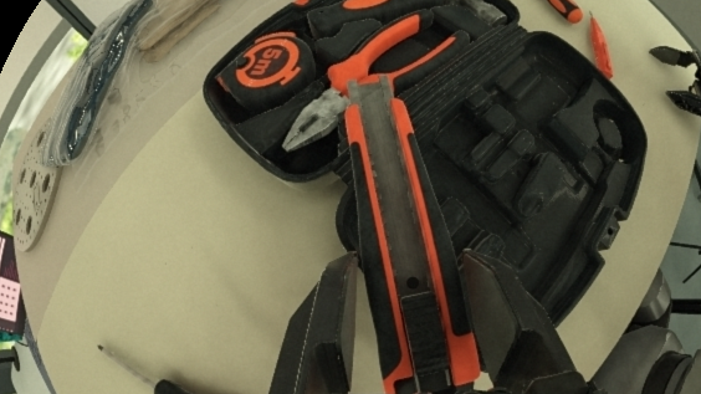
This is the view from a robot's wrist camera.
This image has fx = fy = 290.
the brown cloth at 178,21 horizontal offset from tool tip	215 millimetres left
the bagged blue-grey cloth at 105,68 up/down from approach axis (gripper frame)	132 millimetres up
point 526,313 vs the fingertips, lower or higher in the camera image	Lower
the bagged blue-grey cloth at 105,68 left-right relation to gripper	Left
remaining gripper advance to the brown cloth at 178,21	175 millimetres
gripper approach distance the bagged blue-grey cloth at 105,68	135 millimetres
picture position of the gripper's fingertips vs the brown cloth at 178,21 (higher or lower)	Lower
